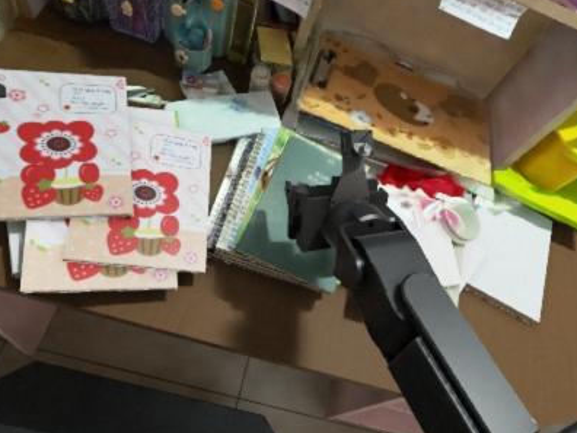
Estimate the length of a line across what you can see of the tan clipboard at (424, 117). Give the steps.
Actual size ≈ 33.5 cm
Endpoints: (312, 70), (489, 144)
Apparent size = √((489 - 312)² + (144 - 70)²) = 192 px
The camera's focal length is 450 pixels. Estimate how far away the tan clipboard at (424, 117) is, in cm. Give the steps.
Depth = focal length · actual size / apparent size = 450 · 33.5 / 192 = 78.5 cm
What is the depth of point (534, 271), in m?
0.754
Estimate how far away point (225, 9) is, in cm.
68.7
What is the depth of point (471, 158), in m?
0.746
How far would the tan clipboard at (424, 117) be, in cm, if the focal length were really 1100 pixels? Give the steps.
Depth = focal length · actual size / apparent size = 1100 · 33.5 / 192 = 191.9 cm
